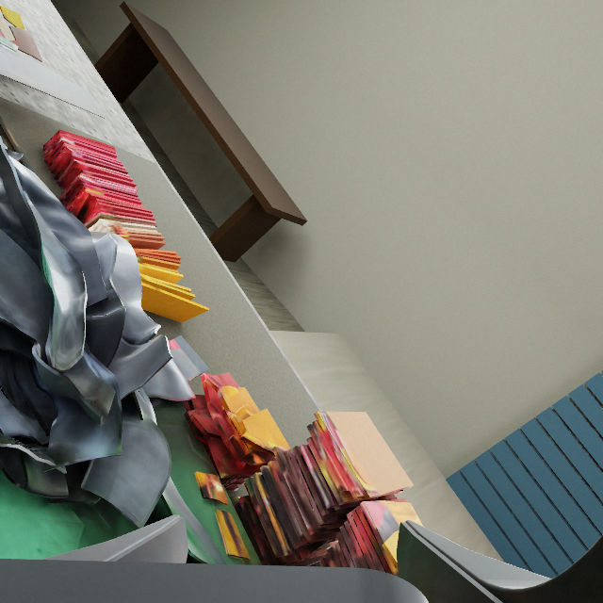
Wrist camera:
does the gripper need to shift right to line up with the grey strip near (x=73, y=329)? No
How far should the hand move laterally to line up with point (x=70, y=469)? I need to move sideways to line up with point (x=70, y=469), and the move is 14.6 cm to the left.
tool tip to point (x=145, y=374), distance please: Distance from the fingertips to point (x=145, y=374): 28.7 cm.
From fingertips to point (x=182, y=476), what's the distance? Point (x=182, y=476) sits 37.4 cm from the gripper's fingertips.
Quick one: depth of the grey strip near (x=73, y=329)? From the viewpoint of this photo, the grey strip near (x=73, y=329) is 43.9 cm away.
